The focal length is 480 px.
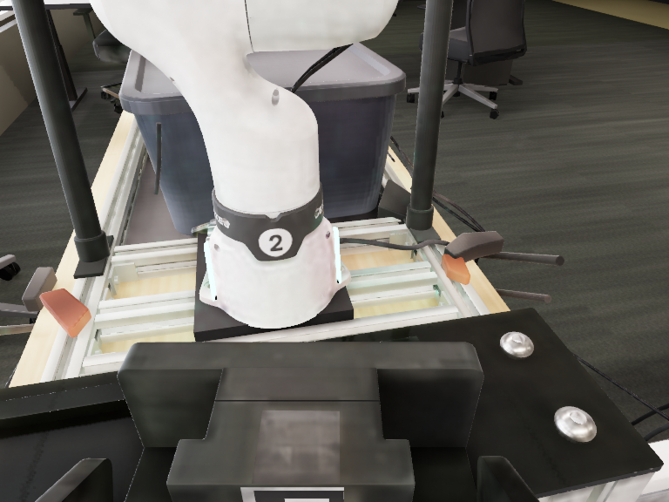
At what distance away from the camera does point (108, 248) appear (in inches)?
26.02

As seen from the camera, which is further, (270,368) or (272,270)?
(272,270)

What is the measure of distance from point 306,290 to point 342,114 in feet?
0.945

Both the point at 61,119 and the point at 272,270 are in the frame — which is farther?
the point at 61,119

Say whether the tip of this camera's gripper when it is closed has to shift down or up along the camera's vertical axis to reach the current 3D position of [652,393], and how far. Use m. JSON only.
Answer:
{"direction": "down", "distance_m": 0.345}

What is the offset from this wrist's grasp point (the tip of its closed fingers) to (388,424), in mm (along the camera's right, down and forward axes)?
(26, -6, 18)

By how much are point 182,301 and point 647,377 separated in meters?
1.396

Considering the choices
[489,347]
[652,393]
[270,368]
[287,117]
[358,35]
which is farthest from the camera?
[652,393]

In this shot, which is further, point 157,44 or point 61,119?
point 61,119

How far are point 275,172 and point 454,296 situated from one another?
0.955 ft

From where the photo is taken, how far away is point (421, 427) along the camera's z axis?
0.474 feet

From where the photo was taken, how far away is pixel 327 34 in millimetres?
391

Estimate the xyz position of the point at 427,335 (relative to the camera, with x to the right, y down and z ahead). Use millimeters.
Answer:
(40, 36, 206)

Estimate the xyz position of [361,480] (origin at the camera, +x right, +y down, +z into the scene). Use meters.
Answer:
(0.006, 0.050, 0.104)

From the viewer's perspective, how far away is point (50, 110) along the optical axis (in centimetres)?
56.7

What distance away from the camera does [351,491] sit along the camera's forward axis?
0.105 meters

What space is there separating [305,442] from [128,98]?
618mm

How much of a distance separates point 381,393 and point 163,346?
64mm

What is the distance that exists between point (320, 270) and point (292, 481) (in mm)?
442

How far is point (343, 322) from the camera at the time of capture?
0.567 metres

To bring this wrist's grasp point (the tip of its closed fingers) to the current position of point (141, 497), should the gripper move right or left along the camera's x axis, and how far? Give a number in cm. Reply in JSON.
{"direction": "left", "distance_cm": 4.6}

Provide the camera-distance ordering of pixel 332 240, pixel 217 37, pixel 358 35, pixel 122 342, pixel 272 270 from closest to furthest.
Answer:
1. pixel 217 37
2. pixel 358 35
3. pixel 272 270
4. pixel 332 240
5. pixel 122 342

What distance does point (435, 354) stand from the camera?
0.441ft

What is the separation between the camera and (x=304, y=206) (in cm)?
48.2

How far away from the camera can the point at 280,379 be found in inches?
5.00

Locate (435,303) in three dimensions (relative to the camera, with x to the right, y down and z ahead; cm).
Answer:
(13.8, 7.2, 65.2)

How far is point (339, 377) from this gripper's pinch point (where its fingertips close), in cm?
2.6
